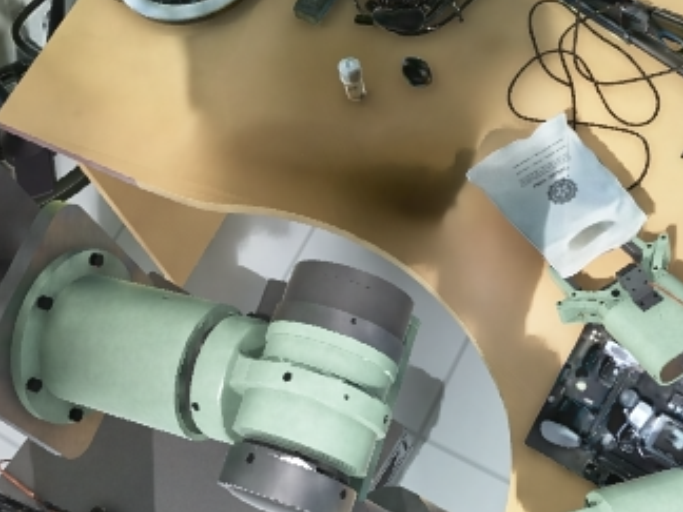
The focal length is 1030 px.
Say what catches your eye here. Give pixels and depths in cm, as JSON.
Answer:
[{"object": "pale blue-white bag", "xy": [582, 222], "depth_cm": 120.6}]

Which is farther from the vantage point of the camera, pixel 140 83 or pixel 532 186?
pixel 140 83

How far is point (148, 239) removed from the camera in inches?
78.12

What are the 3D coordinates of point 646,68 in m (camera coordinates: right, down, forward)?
(0.404, -0.251, 1.390)

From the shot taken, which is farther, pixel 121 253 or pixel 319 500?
pixel 121 253

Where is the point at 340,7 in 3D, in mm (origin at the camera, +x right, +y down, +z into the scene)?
(-2, -369, 1506)

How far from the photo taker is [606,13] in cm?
141.3

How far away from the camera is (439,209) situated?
4.434 feet

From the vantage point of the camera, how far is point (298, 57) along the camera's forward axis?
4.861 ft

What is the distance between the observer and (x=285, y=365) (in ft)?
2.052

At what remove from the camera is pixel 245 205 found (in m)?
1.397

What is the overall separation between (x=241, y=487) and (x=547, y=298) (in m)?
0.742

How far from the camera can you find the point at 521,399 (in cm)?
123.9

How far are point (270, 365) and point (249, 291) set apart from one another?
1.553 meters

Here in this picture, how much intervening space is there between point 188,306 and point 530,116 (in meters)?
0.817

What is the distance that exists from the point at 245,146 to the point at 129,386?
0.800 metres

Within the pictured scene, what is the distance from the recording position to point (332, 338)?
24.85 inches

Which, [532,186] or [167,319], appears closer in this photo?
[167,319]
